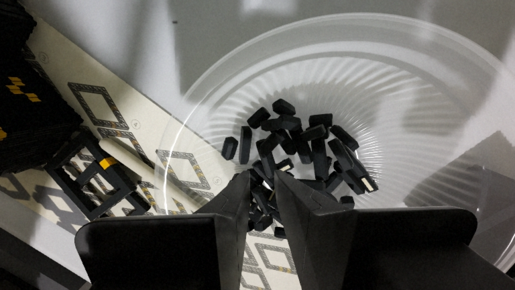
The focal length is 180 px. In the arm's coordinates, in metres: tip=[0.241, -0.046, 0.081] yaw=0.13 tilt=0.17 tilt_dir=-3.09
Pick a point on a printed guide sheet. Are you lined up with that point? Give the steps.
Printed guide sheet: at (135, 122)
Going straight down, the gripper lands at: (264, 166)
Gap right in the image ≈ -0.104 m
Gap up in the image ≈ 0.028 m
Image right, in the arm's axes = (cos(yaw), sin(yaw)) = (cos(0.13), sin(0.13)) = (0.992, 0.130)
Image up, in the arm's axes = (-sin(yaw), cos(yaw)) = (-0.130, 0.992)
Move = gap right * image right + gap up * image up = -0.104 * (0.992, 0.130) + 0.028 * (-0.130, 0.992) = (-0.107, 0.014) m
Target = tip + move = (0.241, -0.046) + (-0.107, 0.014) = (0.134, -0.032) m
Length of the move = sqrt((-0.107)^2 + 0.014^2) = 0.108 m
Lined up (within 0.02 m)? 0.108 >= 0.02, so no
